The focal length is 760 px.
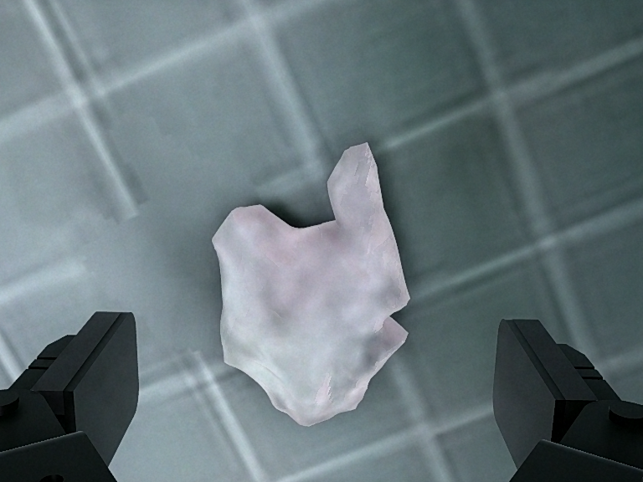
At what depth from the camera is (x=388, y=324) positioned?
0.183m

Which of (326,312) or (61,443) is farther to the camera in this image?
(326,312)

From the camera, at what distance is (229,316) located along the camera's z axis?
0.176 metres

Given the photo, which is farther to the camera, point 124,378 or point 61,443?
point 124,378

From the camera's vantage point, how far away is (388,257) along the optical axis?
174 millimetres

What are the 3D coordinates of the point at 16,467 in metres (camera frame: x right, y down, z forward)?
(-0.034, 0.025, 0.084)

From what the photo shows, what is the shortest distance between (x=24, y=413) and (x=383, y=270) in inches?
3.47

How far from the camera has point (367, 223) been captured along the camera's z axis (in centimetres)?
16.7

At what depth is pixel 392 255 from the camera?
0.175 meters

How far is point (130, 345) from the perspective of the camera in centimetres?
14.8

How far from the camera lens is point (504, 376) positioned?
0.146m

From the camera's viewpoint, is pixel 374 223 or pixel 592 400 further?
pixel 374 223

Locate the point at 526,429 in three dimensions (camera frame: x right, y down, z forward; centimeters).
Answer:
(3.5, 3.3, 13.1)

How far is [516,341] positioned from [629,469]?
0.171 ft

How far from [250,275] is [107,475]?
3.59 inches

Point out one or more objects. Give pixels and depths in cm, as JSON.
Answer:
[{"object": "crumpled tissue", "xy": [311, 280], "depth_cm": 17.2}]

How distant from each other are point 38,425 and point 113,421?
35 millimetres

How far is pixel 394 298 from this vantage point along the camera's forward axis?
0.174 meters
